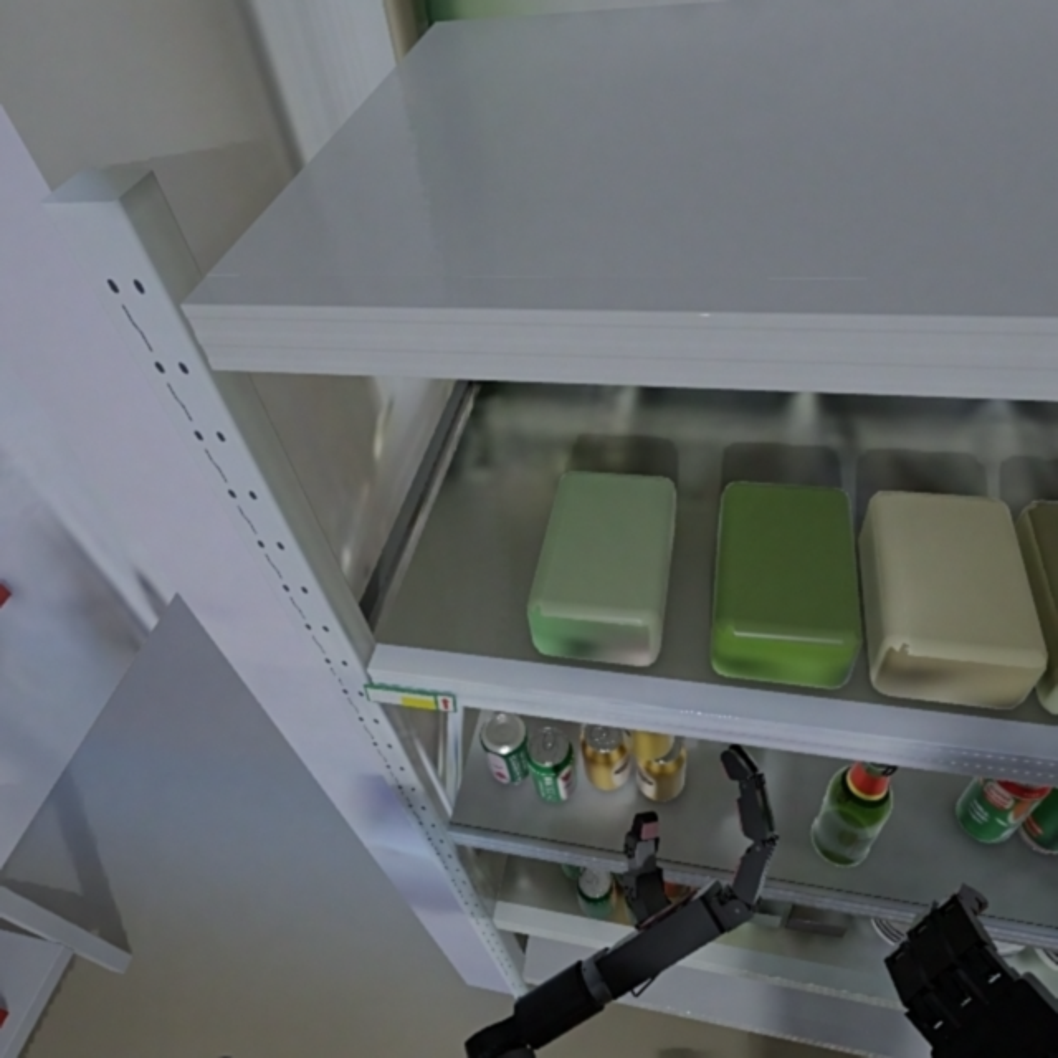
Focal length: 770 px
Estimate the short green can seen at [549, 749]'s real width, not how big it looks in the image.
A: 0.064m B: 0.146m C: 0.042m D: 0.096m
A: 0.064m
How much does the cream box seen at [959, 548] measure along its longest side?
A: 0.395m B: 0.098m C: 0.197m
C: 0.197m
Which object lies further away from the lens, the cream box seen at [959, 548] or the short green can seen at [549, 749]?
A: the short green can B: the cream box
A: the short green can
